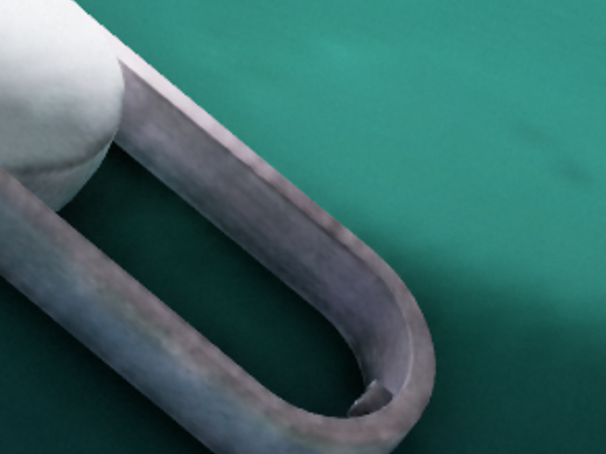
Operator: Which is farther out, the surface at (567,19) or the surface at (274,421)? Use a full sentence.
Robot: Comparing how far the surface at (567,19) and the surface at (274,421) are from the camera, the farther is the surface at (567,19).
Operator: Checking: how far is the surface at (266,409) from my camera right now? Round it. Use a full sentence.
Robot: In this image, the depth of the surface at (266,409) is roughly 39cm.
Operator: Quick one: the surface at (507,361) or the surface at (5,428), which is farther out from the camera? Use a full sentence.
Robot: In terms of distance to the camera, between the surface at (5,428) and the surface at (507,361) the larger belongs to the surface at (507,361).
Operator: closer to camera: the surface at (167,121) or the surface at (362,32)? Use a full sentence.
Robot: When the surface at (167,121) and the surface at (362,32) are compared by distance to the camera, the closer is the surface at (167,121).
